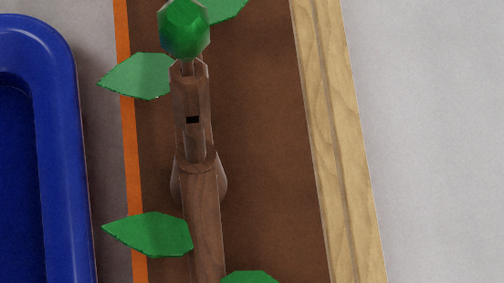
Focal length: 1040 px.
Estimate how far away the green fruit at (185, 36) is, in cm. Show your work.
Physical span ≈ 1.5 cm
Endpoints: (159, 39), (209, 34)
Span in pixels = √((209 − 159)² + (39 − 34)²) = 50 px
Distance from the camera = focal length × physical span / span in pixels = 1040 × 1.5 / 50 = 31.2 cm
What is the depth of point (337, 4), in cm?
31.5
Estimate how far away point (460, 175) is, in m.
0.491
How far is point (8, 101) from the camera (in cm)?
49.2
